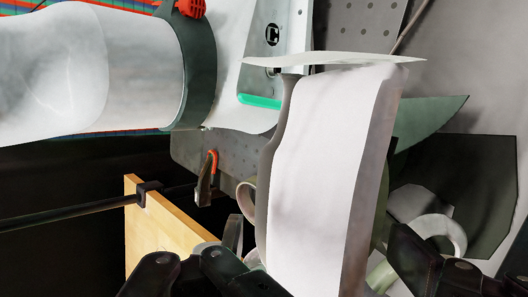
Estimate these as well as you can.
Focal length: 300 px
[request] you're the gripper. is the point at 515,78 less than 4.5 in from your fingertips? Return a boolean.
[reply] false
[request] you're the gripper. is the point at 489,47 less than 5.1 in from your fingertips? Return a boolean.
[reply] false
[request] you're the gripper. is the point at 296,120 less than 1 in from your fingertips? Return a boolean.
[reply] false
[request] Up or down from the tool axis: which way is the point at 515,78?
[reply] up
